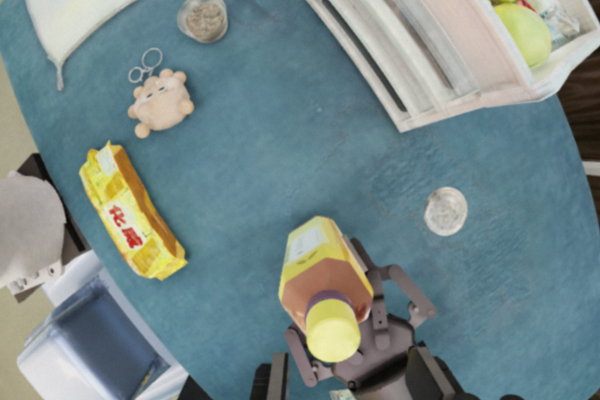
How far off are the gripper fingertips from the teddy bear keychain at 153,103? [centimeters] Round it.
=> 32cm
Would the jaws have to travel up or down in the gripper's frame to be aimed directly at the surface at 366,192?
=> up
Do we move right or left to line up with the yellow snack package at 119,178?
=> left
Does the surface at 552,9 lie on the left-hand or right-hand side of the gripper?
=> right
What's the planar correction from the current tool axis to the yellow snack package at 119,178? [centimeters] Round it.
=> left: 24cm, up: 8cm
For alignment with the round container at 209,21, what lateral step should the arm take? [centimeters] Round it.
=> left: 13cm
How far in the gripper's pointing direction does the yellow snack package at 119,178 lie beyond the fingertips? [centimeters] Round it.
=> 22cm
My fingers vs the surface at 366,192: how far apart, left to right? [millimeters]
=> right: 58mm
